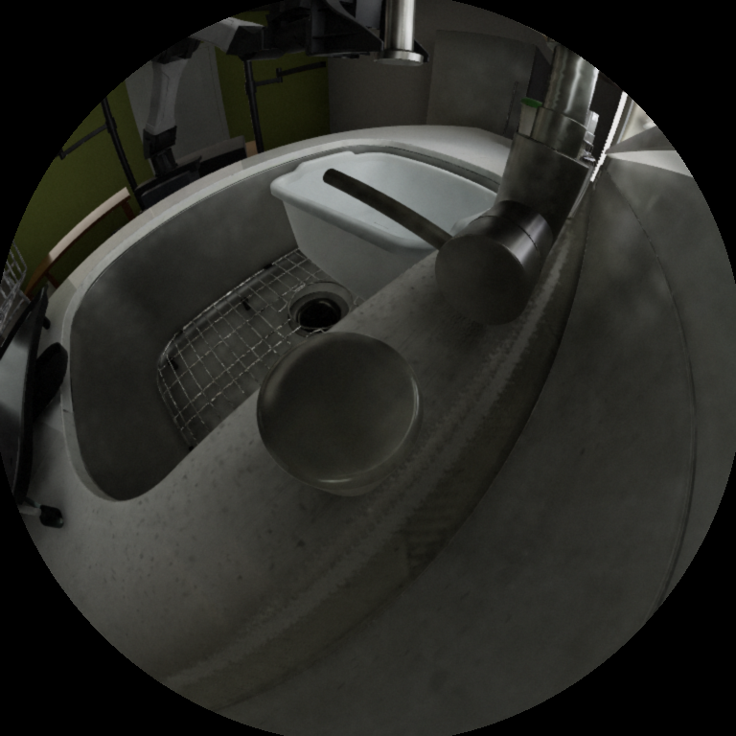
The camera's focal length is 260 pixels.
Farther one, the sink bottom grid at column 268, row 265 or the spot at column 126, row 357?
the sink bottom grid at column 268, row 265
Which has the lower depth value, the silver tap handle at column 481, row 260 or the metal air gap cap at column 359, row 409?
the metal air gap cap
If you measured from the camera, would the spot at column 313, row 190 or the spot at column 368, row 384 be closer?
the spot at column 368, row 384
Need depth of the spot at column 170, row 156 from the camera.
36.0 cm
